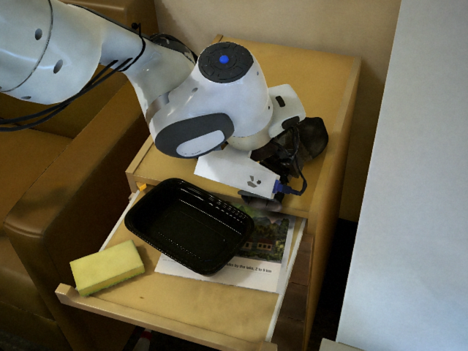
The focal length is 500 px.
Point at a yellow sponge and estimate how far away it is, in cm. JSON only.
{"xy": [126, 259], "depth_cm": 88.4}
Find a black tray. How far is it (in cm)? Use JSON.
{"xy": [175, 210], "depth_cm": 98.2}
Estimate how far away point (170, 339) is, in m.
1.549
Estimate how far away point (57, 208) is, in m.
1.012
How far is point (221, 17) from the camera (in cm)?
133.5
